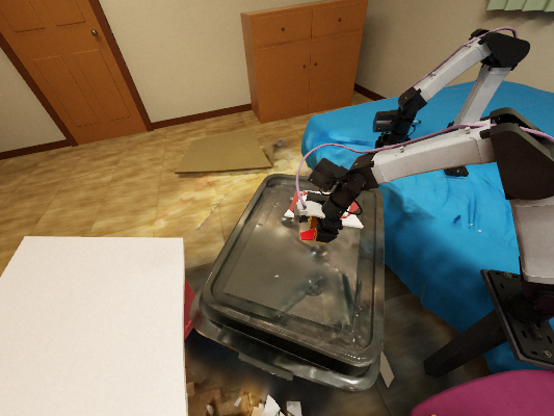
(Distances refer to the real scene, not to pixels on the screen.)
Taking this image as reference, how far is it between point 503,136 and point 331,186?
0.307 meters

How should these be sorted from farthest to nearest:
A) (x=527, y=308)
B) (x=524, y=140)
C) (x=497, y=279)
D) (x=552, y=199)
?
(x=497, y=279), (x=527, y=308), (x=552, y=199), (x=524, y=140)

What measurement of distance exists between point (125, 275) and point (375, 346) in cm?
75.3

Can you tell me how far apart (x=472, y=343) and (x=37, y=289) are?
4.363ft

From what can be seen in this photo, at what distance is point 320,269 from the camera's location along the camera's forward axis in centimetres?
72.2

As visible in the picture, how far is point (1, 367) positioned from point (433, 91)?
1.432 m

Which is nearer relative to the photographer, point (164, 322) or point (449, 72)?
point (164, 322)

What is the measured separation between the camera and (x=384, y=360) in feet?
3.038

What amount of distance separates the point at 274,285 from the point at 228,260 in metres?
0.185

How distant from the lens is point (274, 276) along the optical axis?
0.716m

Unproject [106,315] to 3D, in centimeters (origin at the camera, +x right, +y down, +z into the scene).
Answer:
(-47.2, 29.7, 59.8)

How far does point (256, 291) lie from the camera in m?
0.675

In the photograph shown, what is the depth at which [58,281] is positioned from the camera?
2.395 ft

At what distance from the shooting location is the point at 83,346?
0.529m

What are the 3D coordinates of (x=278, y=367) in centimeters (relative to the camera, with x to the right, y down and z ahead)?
(-0.1, 39.0, 56.7)

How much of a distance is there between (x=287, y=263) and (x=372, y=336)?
28.7 centimetres

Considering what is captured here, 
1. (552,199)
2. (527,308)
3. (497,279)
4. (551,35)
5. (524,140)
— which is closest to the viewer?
(524,140)

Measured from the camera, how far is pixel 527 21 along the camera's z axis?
1.487m

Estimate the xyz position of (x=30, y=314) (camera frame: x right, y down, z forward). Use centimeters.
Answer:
(-73.4, 31.7, 62.5)

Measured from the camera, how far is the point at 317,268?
72.4 centimetres

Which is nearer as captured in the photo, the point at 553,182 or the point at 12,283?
the point at 553,182

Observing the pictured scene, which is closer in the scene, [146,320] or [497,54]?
[146,320]

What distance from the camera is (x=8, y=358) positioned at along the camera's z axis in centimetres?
52.0
